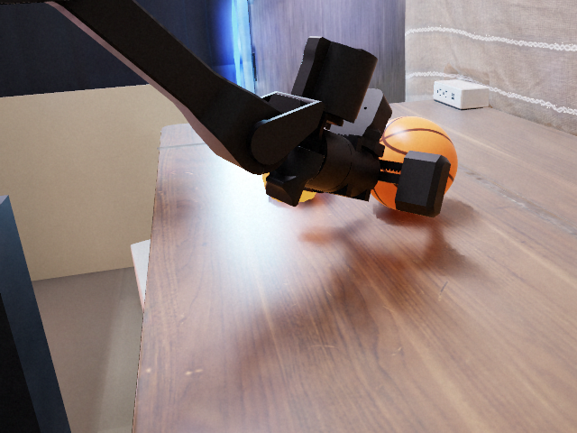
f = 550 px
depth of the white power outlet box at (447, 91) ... 128.4 centimetres
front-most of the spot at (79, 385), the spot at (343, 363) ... the spot at (343, 363)
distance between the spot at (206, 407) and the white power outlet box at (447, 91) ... 108.1 centimetres
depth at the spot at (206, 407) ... 38.7 centimetres
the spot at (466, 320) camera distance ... 46.7 centimetres
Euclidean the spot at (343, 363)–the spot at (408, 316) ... 8.7 centimetres
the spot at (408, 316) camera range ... 47.8 centimetres
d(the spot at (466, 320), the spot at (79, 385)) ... 162.8 centimetres
